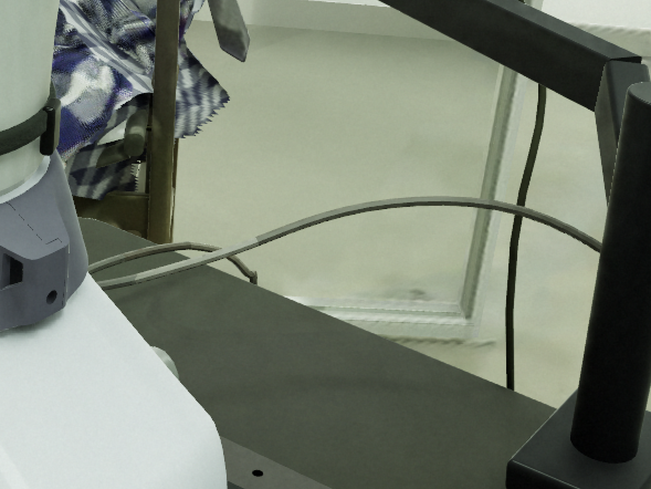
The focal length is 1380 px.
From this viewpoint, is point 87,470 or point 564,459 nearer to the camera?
point 87,470

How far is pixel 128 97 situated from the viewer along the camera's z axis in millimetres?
1631

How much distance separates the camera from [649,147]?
21.39 inches

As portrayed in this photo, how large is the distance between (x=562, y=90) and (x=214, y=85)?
1359mm

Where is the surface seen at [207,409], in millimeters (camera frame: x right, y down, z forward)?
(-59, 83, 691)

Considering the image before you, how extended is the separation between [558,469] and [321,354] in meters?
0.174

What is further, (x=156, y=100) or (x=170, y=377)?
(x=156, y=100)

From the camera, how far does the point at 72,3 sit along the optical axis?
70.29 inches

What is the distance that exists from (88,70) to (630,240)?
1157 mm

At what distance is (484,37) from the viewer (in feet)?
2.267

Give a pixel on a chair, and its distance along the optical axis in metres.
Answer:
(146,221), 1.750 metres

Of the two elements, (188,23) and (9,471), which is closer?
(9,471)

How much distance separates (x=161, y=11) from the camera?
5.428ft

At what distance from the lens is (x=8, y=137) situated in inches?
16.48

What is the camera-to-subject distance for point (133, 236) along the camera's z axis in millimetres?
854

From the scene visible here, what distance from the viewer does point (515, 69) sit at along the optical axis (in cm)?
67.3

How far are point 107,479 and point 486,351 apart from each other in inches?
83.09

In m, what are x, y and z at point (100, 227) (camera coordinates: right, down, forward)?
(-0.141, -0.011, 0.859)
